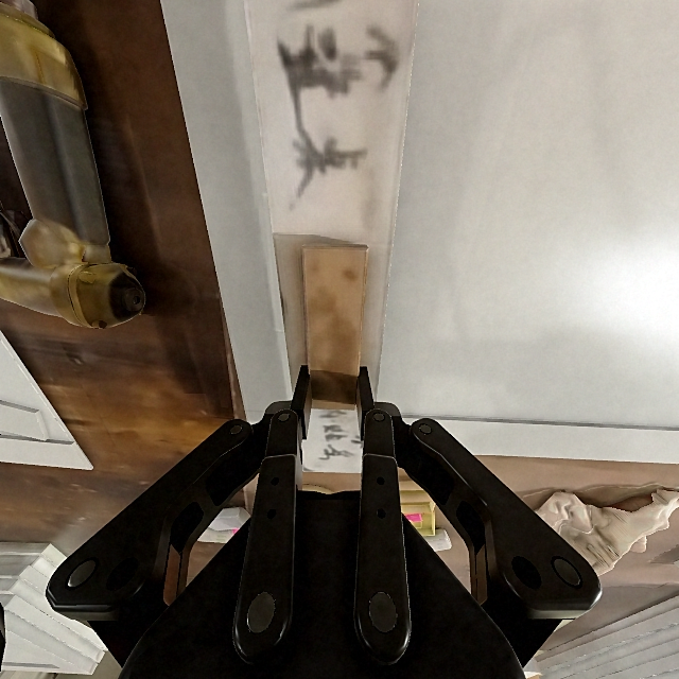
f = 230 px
What's the depth of the nail gun seen at <52, 145> in this frame? In centimetres, please. Roughly is fine. -> 14 centimeters
How far back from the lens is the door seen at <660, 636>? In centimetres, please. Roughly is fine. -> 51 centimeters
depth of the white panel seen at <13, 368>
In centimetres, please. Roughly is fine. -> 24 centimeters
If I'm looking through this camera, how far away is point <297, 661>? In centimetres, please. Roughly is fine. -> 5 centimeters
Determine the distance from the white panel seen at <13, 368> to point <315, 212>. In centimetres, please. Roughly is fine. -> 38 centimeters
